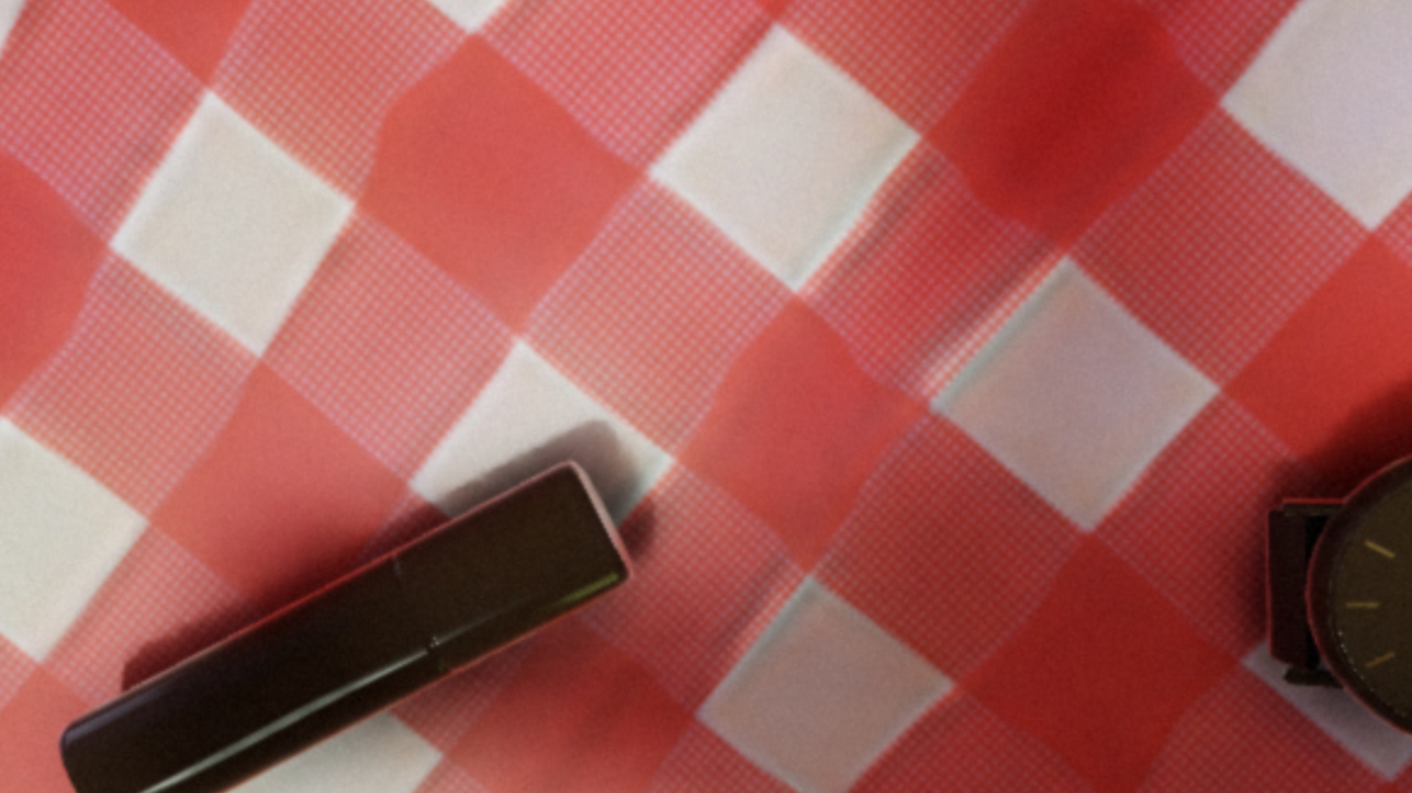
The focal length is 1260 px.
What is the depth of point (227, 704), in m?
0.154
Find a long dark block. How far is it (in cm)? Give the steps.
Pixel: (461, 570)
Edge pixels: (416, 616), (609, 515)
Size in the image = sqrt((609 - 416)^2 + (616 - 515)^2) = 218 px
Real size ≈ 2.7 cm
Depth = focal length * real size / size in the image = 1260 * 2.7 / 218 = 15.6 cm
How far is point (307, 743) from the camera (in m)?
0.156
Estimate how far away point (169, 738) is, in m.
0.154
